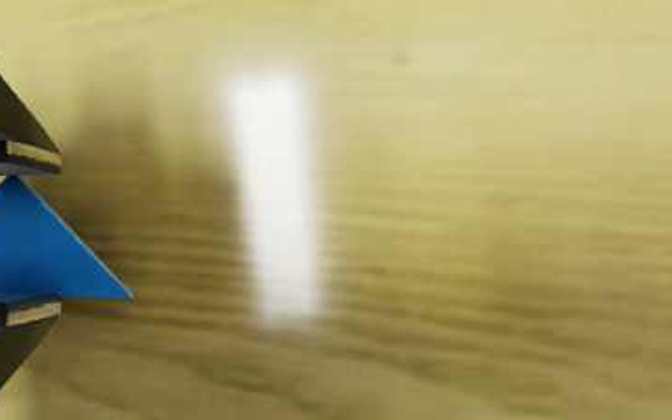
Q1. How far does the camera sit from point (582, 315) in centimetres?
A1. 17.4 centimeters.

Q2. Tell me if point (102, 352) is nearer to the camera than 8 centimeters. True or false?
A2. False.

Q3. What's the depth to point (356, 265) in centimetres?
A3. 17.9 centimeters.

